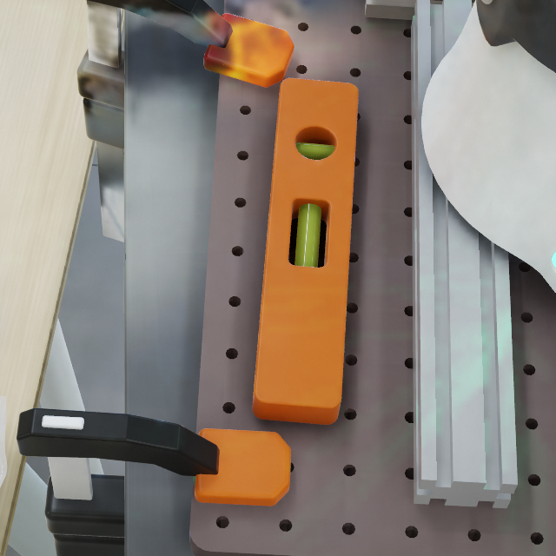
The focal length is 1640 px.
Prompt: Judging by depth only, is the surface at (107, 42) nearer to the viewer than the spirit level near (309, 376)?
Response: no

Prompt: Say how far the surface at (294, 342) is from the spirit level near (309, 376). Answer in cm.
Response: 1.7

Prompt: Camera-to-surface at (367, 453) range, in cm?
Response: 67.8

